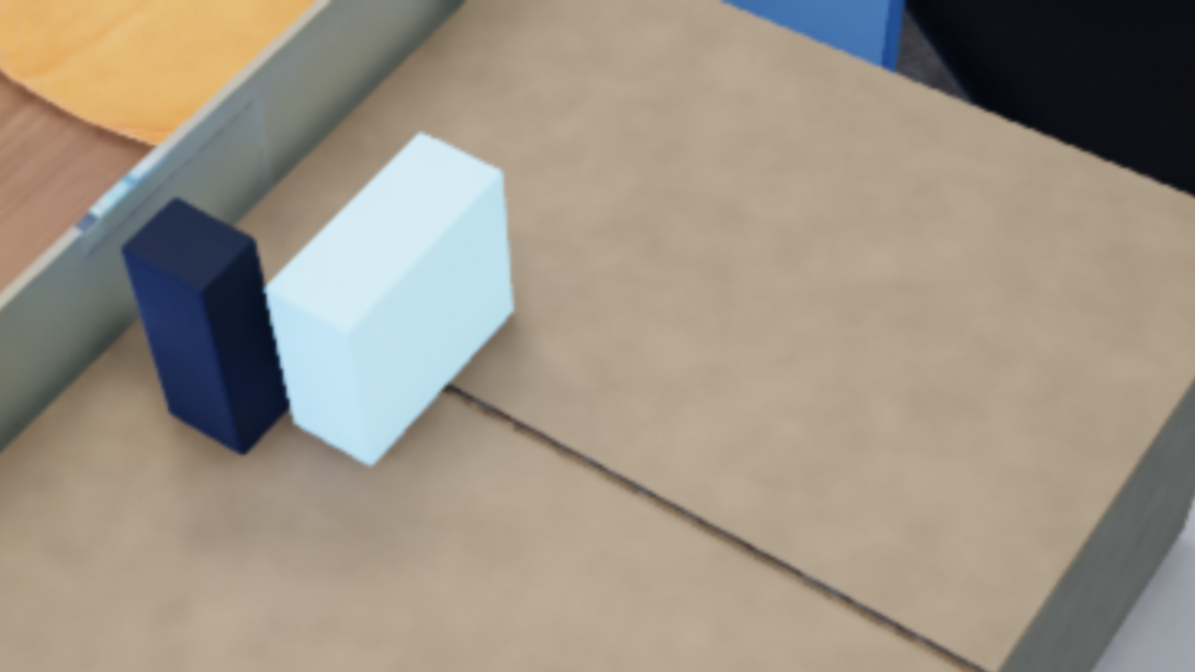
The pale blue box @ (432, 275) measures 12.2 cm across.
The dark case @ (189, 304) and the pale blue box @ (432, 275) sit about 9.2 cm from each other.
